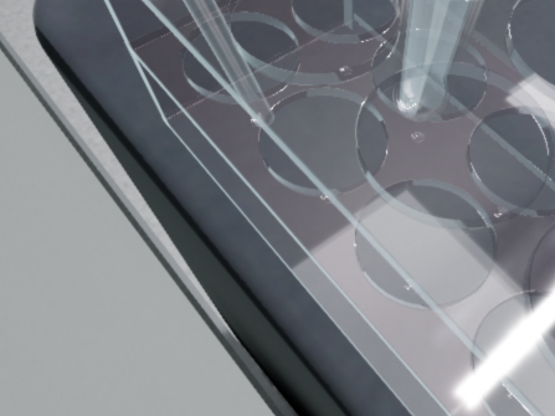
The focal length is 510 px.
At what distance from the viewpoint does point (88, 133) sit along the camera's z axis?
3.881 feet

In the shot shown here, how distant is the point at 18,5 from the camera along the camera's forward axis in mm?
1426

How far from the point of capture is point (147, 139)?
173 millimetres

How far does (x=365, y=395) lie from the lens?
0.399ft

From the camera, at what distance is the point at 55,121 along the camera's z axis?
1212 mm

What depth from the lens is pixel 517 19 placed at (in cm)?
18.4

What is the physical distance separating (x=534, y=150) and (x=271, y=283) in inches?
3.69

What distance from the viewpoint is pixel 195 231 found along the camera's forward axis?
0.156m

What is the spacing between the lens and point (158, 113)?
0.178 meters

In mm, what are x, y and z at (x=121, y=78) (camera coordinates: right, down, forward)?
(-50, -43, 188)

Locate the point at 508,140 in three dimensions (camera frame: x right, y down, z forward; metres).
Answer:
(0.076, -0.022, 0.156)

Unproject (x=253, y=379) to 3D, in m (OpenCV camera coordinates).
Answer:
(-0.033, 0.290, 0.857)

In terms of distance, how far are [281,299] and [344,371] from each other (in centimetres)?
2.6

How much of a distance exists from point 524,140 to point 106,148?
3.579 ft

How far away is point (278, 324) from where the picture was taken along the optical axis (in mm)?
136
